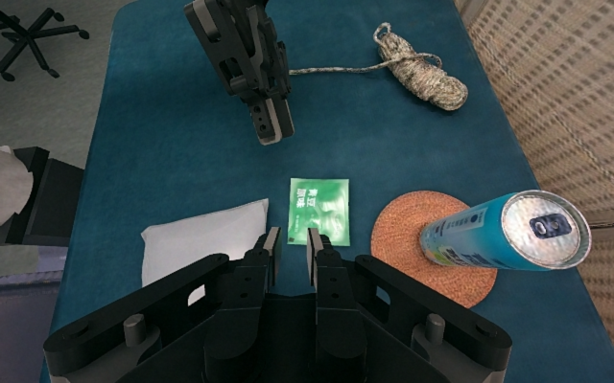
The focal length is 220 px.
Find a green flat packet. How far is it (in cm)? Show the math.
Pixel: (313, 206)
Endpoints: (289, 211), (348, 212)
Span in pixels = √((348 - 289)² + (212 - 211)²) = 59 px
Actual span ≈ 8.6 cm
Depth = focal length × actual span / span in pixels = 220 × 8.6 / 59 = 32.1 cm
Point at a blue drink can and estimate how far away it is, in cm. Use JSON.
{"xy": [523, 239], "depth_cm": 15.0}
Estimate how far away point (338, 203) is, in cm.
31.4
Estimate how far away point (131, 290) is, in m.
0.32
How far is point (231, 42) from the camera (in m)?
0.15
